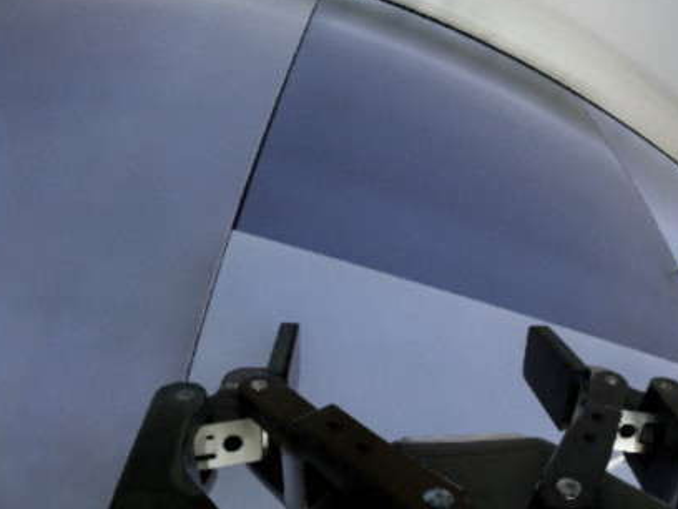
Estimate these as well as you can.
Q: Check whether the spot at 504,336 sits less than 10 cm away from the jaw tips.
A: yes
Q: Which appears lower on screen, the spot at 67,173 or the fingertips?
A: the fingertips
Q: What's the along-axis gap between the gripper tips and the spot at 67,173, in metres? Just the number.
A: 0.074
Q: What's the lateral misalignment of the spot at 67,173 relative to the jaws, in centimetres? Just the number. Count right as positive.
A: -18.2
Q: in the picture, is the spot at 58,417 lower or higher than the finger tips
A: lower
